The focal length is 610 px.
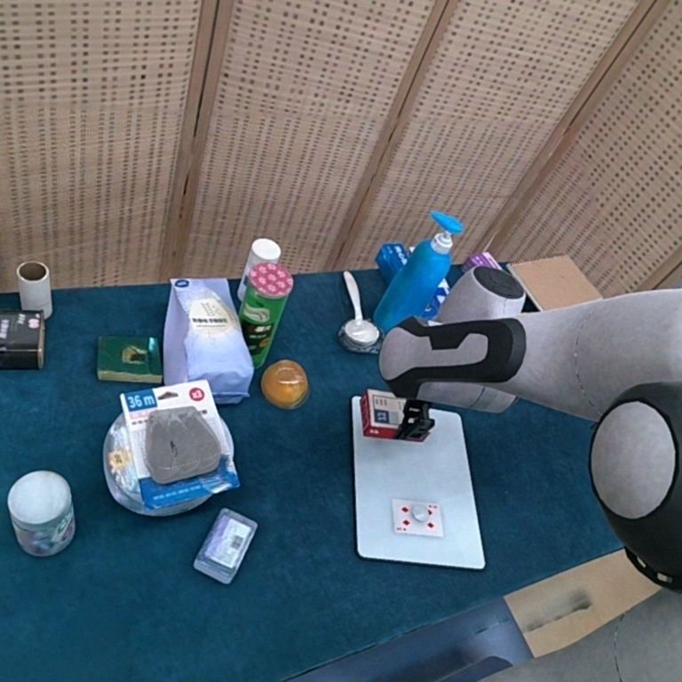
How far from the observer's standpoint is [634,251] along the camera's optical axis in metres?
1.651

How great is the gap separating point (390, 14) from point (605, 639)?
1329mm

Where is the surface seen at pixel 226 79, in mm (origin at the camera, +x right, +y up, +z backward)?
(-266, 609, -1424)

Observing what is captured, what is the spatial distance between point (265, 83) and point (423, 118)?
0.424m

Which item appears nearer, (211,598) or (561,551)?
(211,598)

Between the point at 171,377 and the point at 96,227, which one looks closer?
the point at 171,377

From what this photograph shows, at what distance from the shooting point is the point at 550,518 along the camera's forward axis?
1.116 meters

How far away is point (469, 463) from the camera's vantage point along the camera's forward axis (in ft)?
3.694

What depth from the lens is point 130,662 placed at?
2.529 ft

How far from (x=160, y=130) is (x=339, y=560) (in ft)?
3.502

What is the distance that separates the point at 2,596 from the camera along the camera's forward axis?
770mm

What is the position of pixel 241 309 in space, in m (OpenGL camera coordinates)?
(-0.163, 0.052, -1.010)

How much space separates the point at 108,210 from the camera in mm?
1544

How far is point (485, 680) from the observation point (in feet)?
1.703

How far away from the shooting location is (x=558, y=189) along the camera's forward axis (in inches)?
71.44

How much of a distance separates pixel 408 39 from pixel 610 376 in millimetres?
1200

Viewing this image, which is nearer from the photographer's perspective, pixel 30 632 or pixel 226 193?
pixel 30 632
